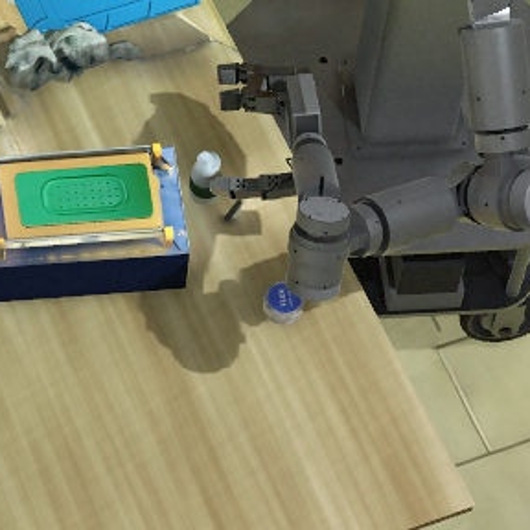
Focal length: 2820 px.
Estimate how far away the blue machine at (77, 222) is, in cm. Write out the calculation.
True size ≈ 18.2 cm
Edge pixels: (72, 150), (83, 295)
Apparent size = √((83 − 72)² + (295 − 150)²) = 145 px
Distance = focal length × true size ÷ apparent size = 2820 × 18.2 ÷ 145 = 354.0 cm
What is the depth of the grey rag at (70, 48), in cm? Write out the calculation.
True size ≈ 6.9 cm
Edge pixels: (65, 27), (78, 77)
Apparent size = √((78 − 65)² + (77 − 27)²) = 52 px
Distance = focal length × true size ÷ apparent size = 2820 × 6.9 ÷ 52 = 374.2 cm
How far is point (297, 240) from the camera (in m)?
3.27
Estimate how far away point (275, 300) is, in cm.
354.6
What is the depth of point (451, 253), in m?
4.19
